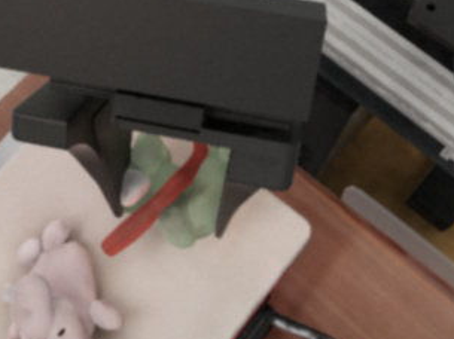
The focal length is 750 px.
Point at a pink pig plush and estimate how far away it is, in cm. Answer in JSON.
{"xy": [48, 308], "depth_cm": 33.2}
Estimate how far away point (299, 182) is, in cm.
49.2
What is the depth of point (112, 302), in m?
0.365
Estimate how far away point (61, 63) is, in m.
0.189
